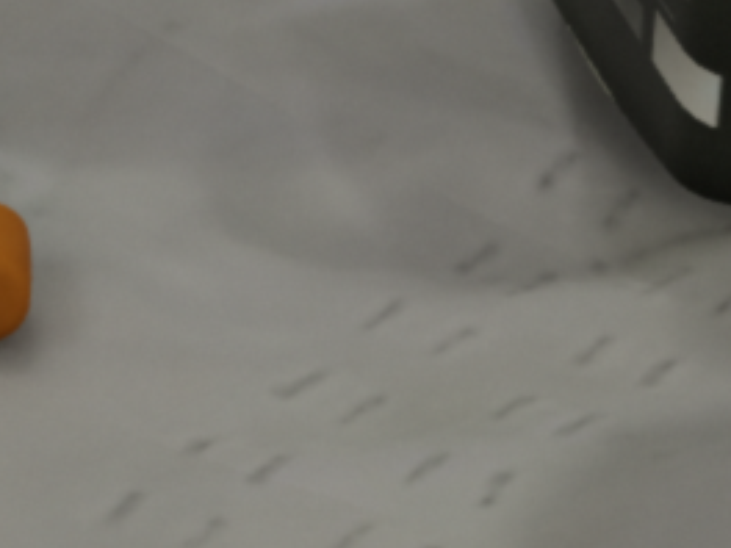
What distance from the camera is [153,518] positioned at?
2.003ft

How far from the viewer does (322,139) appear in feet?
2.319

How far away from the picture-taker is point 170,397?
644mm

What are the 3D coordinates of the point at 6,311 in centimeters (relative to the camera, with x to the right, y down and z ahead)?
(-5.3, 0.6, 64.0)

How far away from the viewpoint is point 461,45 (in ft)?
2.402

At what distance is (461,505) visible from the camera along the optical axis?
0.620 metres

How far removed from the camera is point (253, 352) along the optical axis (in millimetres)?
661

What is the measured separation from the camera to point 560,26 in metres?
0.741

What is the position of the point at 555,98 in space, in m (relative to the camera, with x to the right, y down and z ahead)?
(0.032, -0.030, 0.726)

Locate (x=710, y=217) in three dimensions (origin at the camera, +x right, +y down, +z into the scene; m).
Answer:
(0.056, -0.009, 0.705)

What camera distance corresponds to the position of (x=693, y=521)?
2.001ft

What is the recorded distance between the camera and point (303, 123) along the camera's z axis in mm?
708
